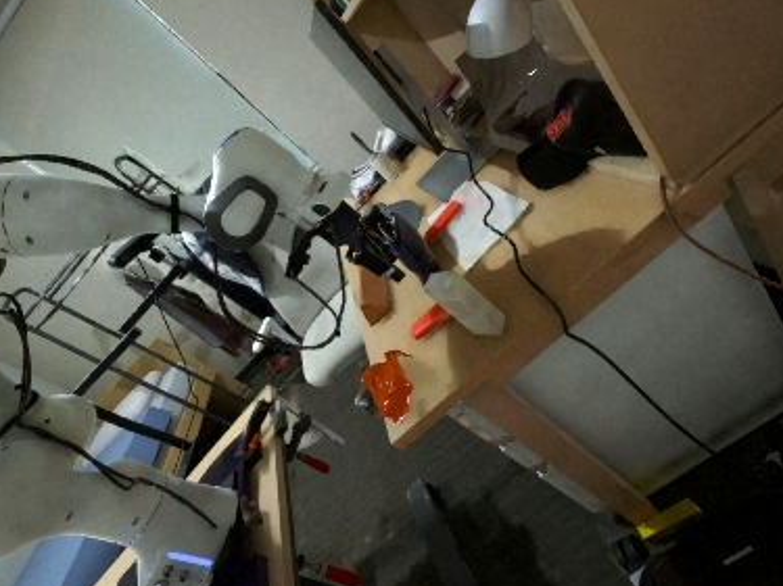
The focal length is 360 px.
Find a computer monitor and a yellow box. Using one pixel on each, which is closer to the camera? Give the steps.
Computer monitor: pixel (399, 101), depth ~ 68.1 cm
Yellow box: pixel (675, 522), depth ~ 81.1 cm
Compare the depths: 68.1 < 81.1
Closer to the camera: computer monitor
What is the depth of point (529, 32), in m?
0.604
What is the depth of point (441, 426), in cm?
146.3
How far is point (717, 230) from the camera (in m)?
0.579
